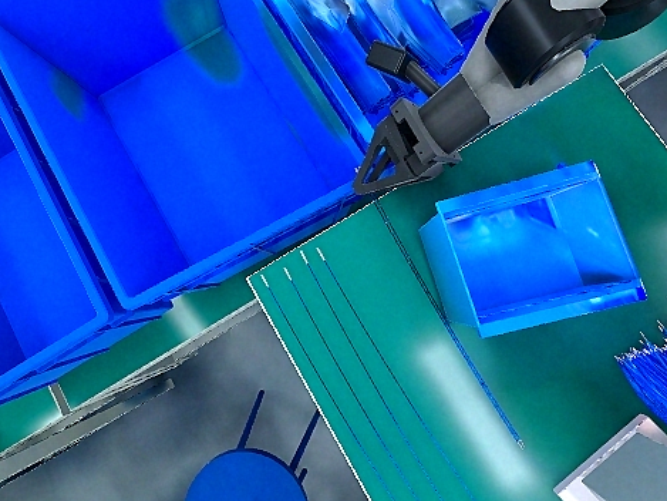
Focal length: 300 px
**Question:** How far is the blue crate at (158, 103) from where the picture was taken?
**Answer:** approx. 0.717 metres

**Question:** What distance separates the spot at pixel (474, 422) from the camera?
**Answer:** approx. 0.342 metres

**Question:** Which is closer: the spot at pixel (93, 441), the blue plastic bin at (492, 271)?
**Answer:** the blue plastic bin at (492, 271)

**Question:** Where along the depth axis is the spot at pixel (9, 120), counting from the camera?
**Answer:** approx. 0.465 metres

